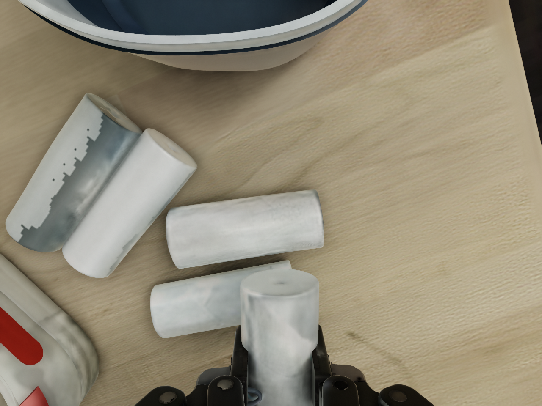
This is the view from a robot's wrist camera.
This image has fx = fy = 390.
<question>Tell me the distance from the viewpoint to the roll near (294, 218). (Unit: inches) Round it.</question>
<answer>About 8 inches from the camera.</answer>
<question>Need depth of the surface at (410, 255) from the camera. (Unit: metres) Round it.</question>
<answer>Around 0.24 metres.</answer>
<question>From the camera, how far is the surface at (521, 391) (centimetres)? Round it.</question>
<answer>26 centimetres, roughly.</answer>
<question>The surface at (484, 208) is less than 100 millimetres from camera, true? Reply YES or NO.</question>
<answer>NO</answer>
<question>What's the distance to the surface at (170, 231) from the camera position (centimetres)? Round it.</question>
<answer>About 20 centimetres.</answer>
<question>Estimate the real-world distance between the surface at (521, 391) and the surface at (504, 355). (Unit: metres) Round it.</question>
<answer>Approximately 0.03 metres.</answer>
